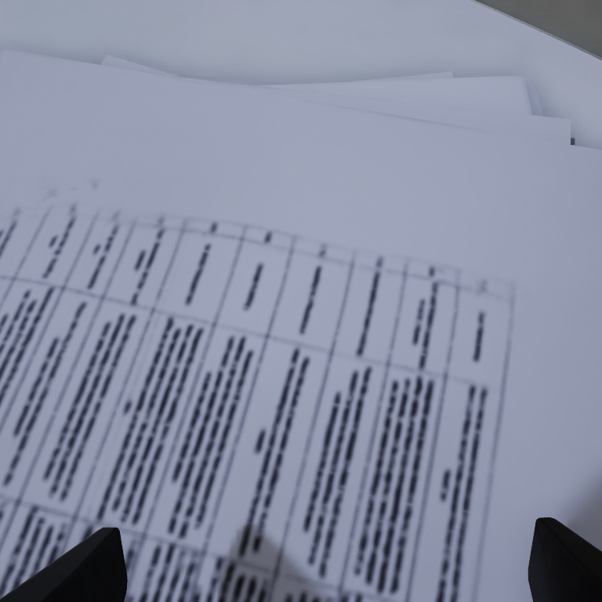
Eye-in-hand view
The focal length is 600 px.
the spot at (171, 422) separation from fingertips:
2.5 inches
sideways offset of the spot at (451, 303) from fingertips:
right 1.3 inches
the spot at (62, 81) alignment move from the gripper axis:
left 3.5 inches; up 3.0 inches
